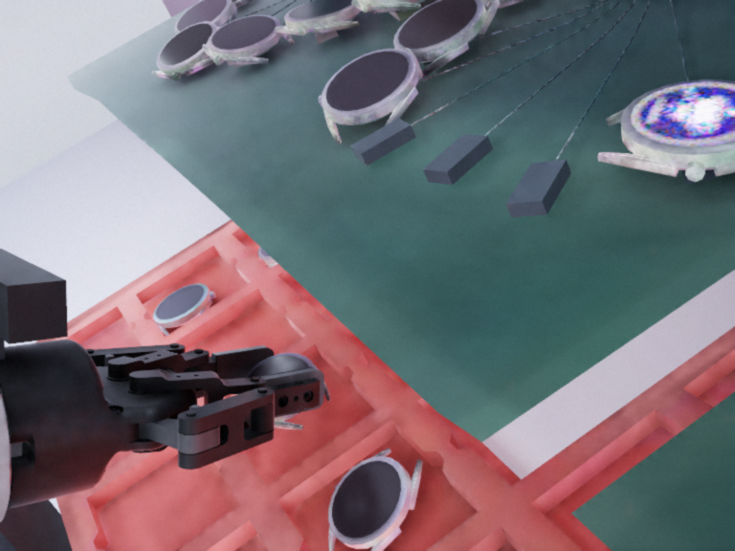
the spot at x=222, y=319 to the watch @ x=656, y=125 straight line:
17.7 inches
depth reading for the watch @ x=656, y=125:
11.6 inches
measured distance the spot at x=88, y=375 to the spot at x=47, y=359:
0.8 inches
